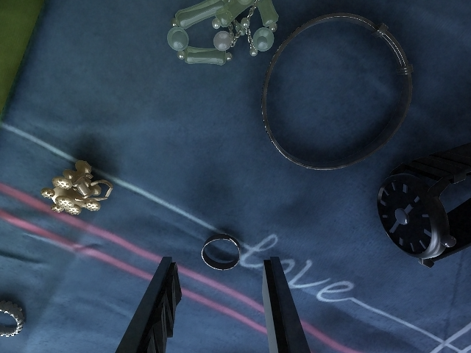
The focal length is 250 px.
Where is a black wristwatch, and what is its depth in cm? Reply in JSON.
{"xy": [426, 240], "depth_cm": 9.4}
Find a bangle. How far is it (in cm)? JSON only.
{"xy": [389, 131], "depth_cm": 10.4}
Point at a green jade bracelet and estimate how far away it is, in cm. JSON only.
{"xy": [232, 8], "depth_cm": 8.5}
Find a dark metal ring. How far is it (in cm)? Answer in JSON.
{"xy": [209, 260], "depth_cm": 13.1}
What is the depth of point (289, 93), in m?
0.104
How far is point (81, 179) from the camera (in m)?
0.106
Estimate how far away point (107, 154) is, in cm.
11.3
